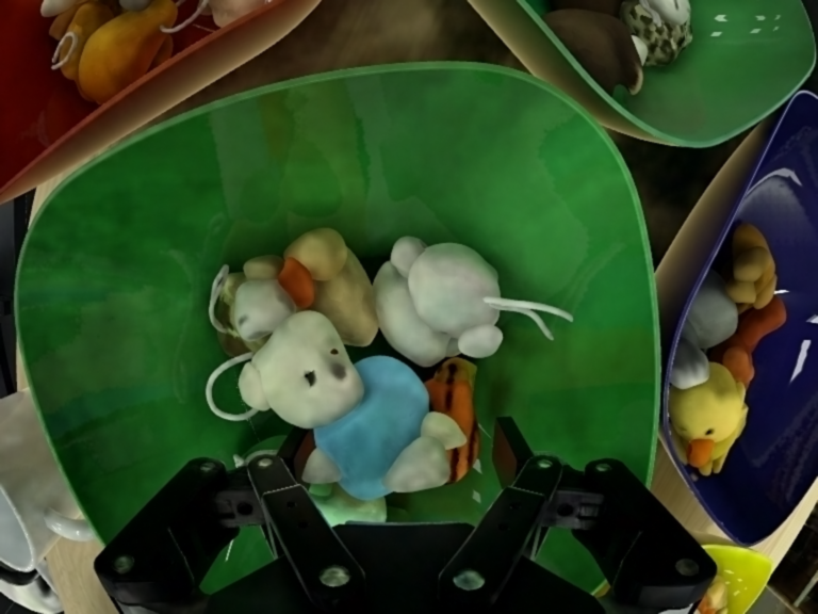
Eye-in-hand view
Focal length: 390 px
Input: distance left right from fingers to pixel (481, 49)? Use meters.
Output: 0.037 right
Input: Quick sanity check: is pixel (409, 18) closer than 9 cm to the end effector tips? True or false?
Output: false
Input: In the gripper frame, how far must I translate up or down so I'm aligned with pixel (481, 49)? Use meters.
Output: 0.176 up
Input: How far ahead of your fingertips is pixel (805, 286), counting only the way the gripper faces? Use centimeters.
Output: 1.3
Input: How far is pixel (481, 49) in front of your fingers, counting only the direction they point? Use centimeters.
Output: 2.2
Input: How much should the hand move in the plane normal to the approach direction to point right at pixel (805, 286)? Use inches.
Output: 10.6 right, 2.6 up
